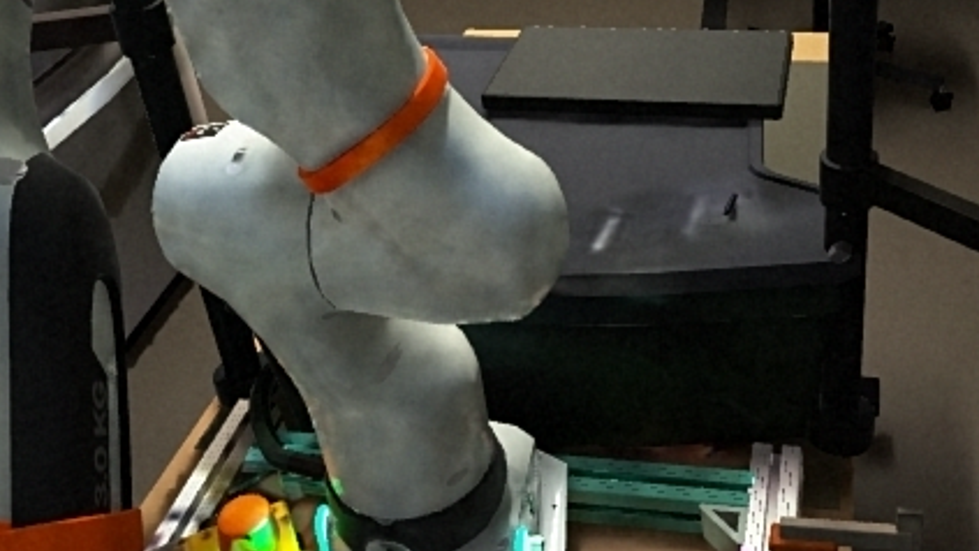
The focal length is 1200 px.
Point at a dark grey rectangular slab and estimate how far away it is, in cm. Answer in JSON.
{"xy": [630, 75], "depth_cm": 119.8}
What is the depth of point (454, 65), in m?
1.305
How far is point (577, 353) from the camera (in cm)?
99.9
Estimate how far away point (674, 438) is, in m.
1.046
